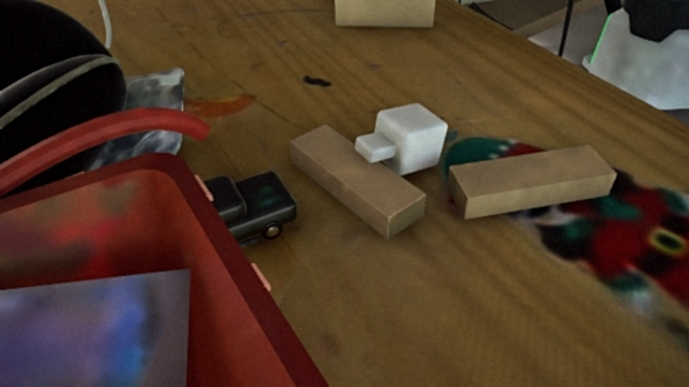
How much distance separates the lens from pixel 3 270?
0.397 feet

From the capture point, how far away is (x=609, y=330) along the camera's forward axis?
0.201 meters

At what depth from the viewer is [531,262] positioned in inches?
8.94

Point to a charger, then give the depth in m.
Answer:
(419, 138), 0.254 m

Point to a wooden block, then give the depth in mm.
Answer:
(534, 189), 243 mm

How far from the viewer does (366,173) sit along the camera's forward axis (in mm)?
251

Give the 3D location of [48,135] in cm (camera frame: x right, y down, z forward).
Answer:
(-12.4, -2.4, 22.0)

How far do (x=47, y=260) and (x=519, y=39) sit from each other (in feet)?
1.158

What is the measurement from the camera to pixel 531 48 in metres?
0.374

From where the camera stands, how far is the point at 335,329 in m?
0.204

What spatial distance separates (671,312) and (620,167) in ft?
0.302

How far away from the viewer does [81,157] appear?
9.45 inches

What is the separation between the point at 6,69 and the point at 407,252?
18.3cm

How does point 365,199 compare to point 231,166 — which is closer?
point 365,199

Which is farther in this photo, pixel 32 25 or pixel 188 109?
pixel 188 109

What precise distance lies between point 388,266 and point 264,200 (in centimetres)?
6.3

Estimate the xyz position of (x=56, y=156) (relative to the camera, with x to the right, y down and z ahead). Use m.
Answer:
(-0.066, -0.009, 0.121)

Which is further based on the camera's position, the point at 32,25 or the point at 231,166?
the point at 231,166

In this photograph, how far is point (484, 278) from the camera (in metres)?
0.221
